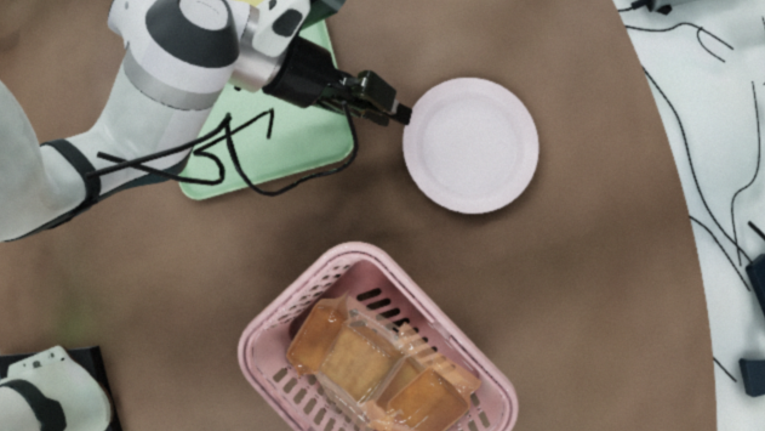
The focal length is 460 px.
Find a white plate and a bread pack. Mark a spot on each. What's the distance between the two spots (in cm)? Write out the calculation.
White plate: pixel (486, 136), depth: about 59.9 cm
Bread pack: pixel (346, 362), depth: about 49.9 cm
Difference in the image plane: about 33.1 cm
Depth difference = 59.9 - 49.9 = 10.0 cm
Total distance = sqrt(difference in the image plane^2 + depth difference^2) = sqrt(33.1^2 + 10.0^2) = 34.6 cm
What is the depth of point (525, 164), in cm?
57.5
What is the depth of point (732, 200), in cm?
53.8
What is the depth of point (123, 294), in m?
0.641
